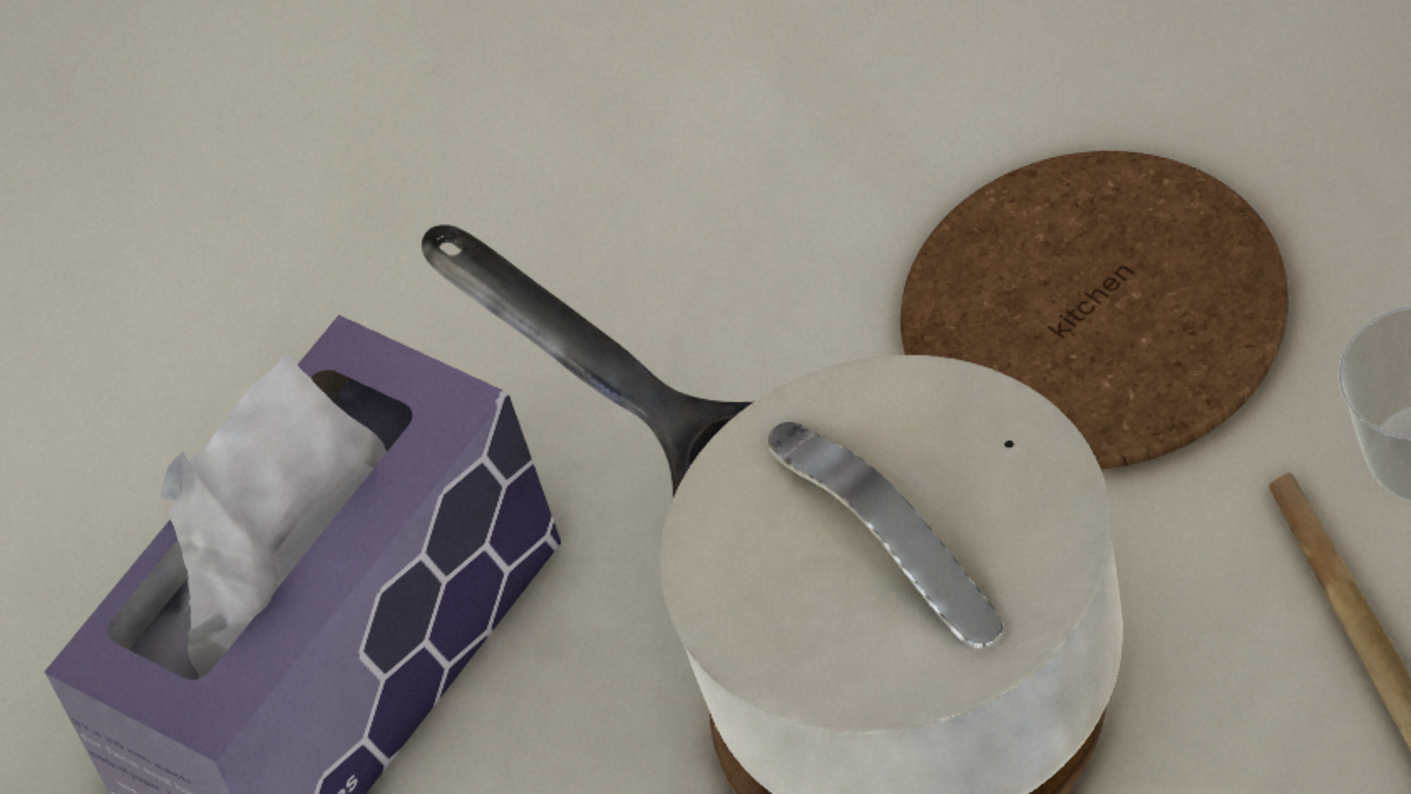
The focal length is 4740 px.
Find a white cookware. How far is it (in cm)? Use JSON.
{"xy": [836, 563], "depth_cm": 210.6}
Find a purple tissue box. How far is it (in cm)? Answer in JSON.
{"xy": [287, 511], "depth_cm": 217.0}
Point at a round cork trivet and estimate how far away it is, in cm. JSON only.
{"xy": [1133, 350], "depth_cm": 229.3}
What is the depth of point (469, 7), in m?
2.517
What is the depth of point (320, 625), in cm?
213.9
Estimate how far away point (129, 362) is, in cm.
241.2
